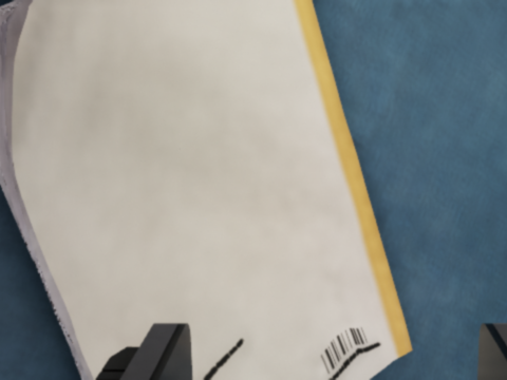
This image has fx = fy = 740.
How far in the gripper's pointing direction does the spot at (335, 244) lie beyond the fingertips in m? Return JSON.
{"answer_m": 0.184}
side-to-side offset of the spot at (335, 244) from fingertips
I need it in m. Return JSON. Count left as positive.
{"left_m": -0.004}
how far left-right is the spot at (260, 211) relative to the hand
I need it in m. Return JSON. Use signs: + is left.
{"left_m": 0.028}
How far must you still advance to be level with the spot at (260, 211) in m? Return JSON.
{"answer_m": 0.164}
